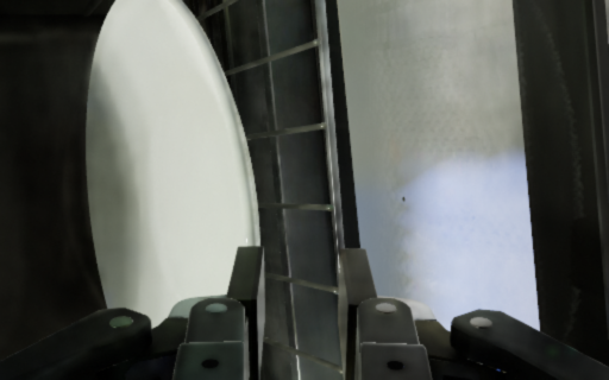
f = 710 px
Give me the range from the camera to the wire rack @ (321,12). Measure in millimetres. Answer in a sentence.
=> The estimated depth of the wire rack @ (321,12) from the camera is 203 mm.
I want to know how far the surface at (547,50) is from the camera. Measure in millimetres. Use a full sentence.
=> The distance from the camera to the surface at (547,50) comes out to 156 mm.
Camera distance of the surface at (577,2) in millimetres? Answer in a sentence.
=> Seen from the camera, the surface at (577,2) lies at a depth of 145 mm.
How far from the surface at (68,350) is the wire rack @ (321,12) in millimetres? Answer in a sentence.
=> A straight line from the wire rack @ (321,12) to the surface at (68,350) would be 120 mm long.
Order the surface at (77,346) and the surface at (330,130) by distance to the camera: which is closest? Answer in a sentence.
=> From the camera's viewpoint, the closer of the surface at (77,346) and the surface at (330,130) is the surface at (77,346).
